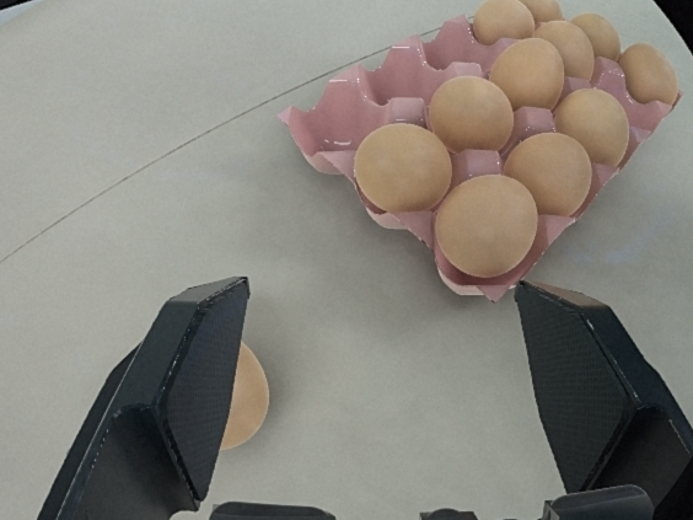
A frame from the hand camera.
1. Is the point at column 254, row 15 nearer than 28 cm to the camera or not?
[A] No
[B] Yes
A
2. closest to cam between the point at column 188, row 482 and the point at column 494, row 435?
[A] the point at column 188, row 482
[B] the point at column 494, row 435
A
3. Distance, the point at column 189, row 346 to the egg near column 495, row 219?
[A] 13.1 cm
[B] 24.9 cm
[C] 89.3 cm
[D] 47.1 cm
A
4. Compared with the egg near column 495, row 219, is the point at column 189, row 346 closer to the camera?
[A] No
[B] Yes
B
